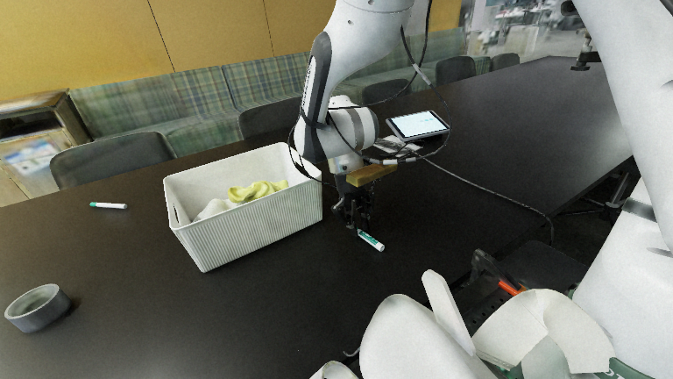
distance camera to the tape roll at 51,307 - 0.606 m.
the tablet at 420,128 observed depth - 1.248 m.
camera range to the surface at 614,252 - 0.255 m.
est. distance the tape roll at 51,307 to the tablet at 420,128 - 1.313 m.
estimated depth of the surface at 38,336 - 0.590 m.
